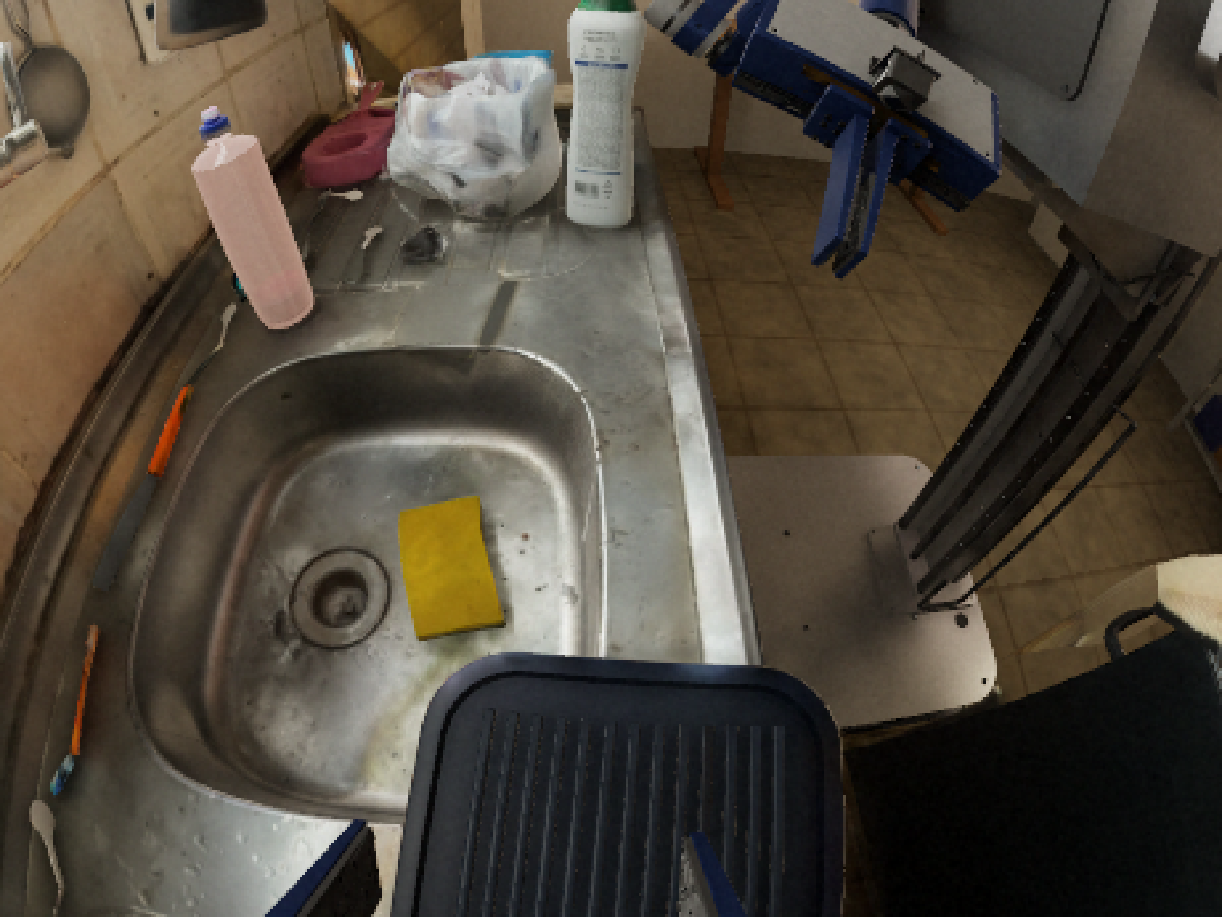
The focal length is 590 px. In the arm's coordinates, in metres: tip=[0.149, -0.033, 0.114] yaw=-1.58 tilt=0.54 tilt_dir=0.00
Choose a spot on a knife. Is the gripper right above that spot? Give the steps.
Knife: pixel (112, 549)
Where the gripper would land: (551, 861)
Offset right in the picture ≈ -0.348 m
Offset up in the picture ≈ 0.165 m
Picture right, in the arm's axes = (cos(yaw), sin(yaw)) = (cos(-1.58), sin(-1.58)) = (-0.009, -1.000)
Picture up, in the arm's axes = (-sin(yaw), cos(yaw)) = (1.000, -0.009)
Move = offset right × picture right + offset up × picture up = -0.348 × (-0.009, -1.000) + 0.165 × (1.000, -0.009) = (0.168, 0.347) m
Goal = tip + move = (0.149, -0.033) + (0.168, 0.347) = (0.317, 0.314) m
Distance to move = √(0.168² + 0.347²) = 0.386 m
Lined up (within 0.02 m)? 0.386 ≥ 0.02, so no
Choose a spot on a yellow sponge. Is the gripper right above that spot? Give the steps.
Yellow sponge: pixel (454, 592)
Where the gripper would land: (551, 861)
Offset right in the picture ≈ -0.085 m
Offset up in the picture ≈ 0.191 m
Picture right, in the arm's axes = (cos(yaw), sin(yaw)) = (cos(-1.58), sin(-1.58)) = (-0.009, -1.000)
Picture up, in the arm's axes = (-sin(yaw), cos(yaw)) = (1.000, -0.009)
Move = offset right × picture right + offset up × picture up = -0.085 × (-0.009, -1.000) + 0.191 × (1.000, -0.009) = (0.192, 0.083) m
Goal = tip + move = (0.149, -0.033) + (0.192, 0.083) = (0.341, 0.050) m
Distance to move = √(0.192² + 0.083²) = 0.209 m
Lined up (within 0.02 m)? 0.209 ≥ 0.02, so no
